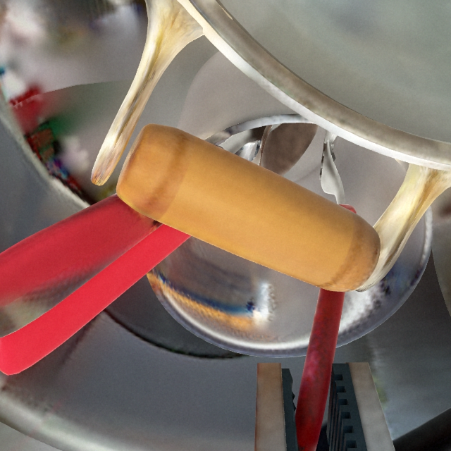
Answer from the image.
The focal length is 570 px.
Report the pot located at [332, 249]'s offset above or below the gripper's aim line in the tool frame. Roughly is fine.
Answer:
Up 0.04 meters
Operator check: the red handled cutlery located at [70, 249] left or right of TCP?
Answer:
Left
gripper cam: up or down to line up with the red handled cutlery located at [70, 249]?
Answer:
Up
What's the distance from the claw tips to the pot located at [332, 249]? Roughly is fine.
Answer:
0.04 meters
